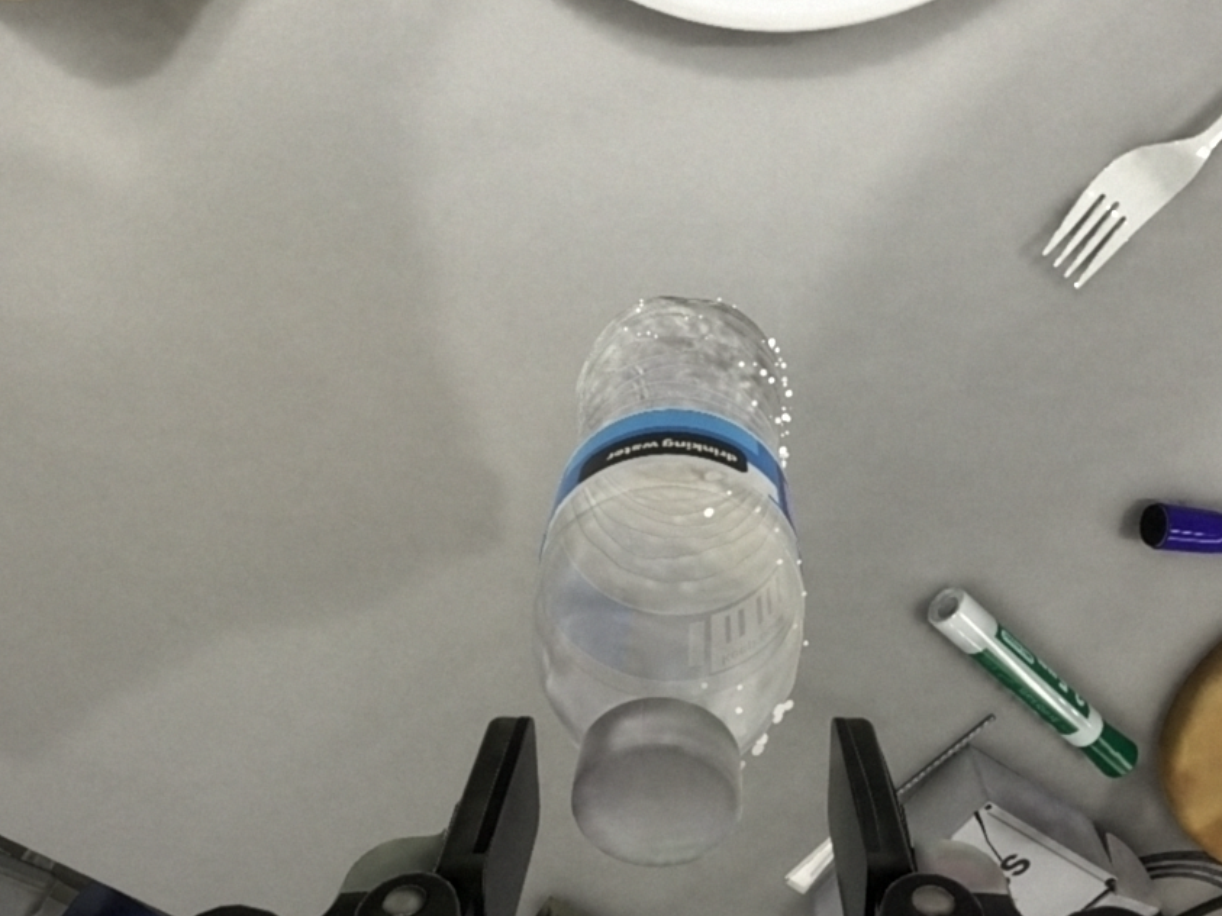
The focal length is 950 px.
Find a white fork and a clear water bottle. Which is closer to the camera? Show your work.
White fork: at (1161, 165), depth ≈ 30.6 cm
Clear water bottle: at (679, 615), depth ≈ 17.9 cm
Compare the depths: 17.9 < 30.6
Closer to the camera: clear water bottle
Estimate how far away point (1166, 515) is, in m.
0.35
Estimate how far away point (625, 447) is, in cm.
22.3
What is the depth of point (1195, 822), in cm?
41.9
